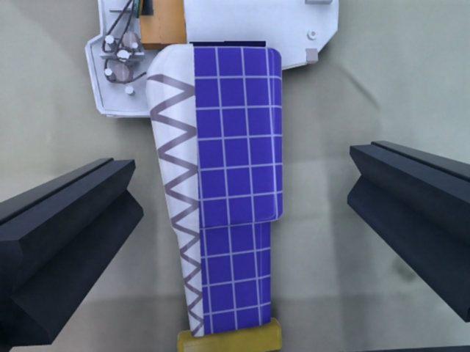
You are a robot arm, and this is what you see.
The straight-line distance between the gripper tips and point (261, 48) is 5 cm.
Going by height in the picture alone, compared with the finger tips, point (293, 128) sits higher.
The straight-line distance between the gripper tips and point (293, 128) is 4 cm.
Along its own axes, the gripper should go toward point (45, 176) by 9 cm to the left and 1 cm down.
